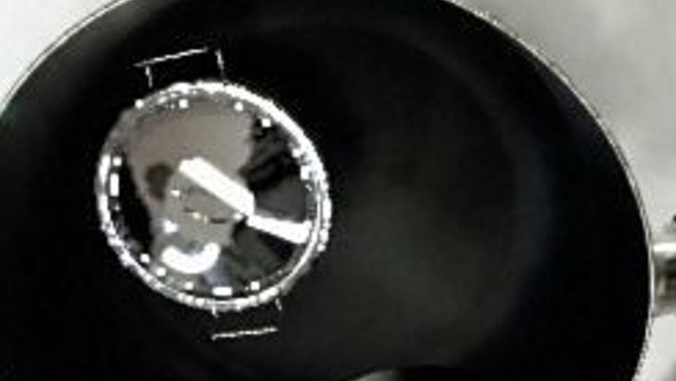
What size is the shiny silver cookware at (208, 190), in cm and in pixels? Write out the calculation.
Physical size ≈ 9.9 cm
Endpoints: (127, 109), (299, 281)
Apparent size = √((299 − 127)² + (281 − 109)²) = 243 px
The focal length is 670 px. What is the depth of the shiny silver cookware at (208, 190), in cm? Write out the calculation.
Depth = focal length × physical size / apparent size = 670 × 9.9 / 243 = 27.3 cm
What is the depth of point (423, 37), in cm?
26.9
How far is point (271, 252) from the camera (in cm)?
27.2
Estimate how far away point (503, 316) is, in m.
0.325
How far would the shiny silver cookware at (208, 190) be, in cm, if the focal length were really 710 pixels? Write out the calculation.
Depth = focal length × physical size / apparent size = 710 × 9.9 / 243 = 28.9 cm
